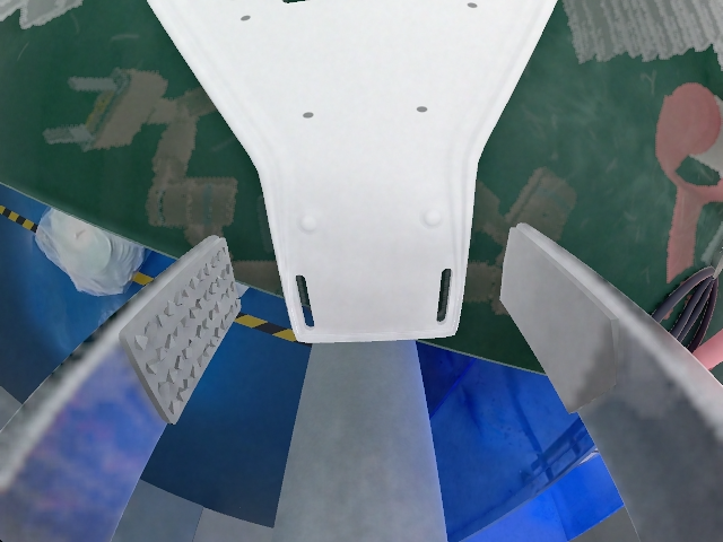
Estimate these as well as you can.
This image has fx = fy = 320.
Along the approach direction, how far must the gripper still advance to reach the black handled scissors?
2.0 centimeters.
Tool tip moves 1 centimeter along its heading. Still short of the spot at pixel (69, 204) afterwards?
Yep.
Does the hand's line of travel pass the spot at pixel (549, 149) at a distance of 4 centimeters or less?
Nope.
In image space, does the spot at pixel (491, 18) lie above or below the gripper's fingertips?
Above.
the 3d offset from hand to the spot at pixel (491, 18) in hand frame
4.0 centimeters right; 8.1 centimeters up; 2.0 centimeters forward.
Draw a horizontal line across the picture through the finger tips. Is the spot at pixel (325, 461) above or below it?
Below.
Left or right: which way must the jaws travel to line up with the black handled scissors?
Right.
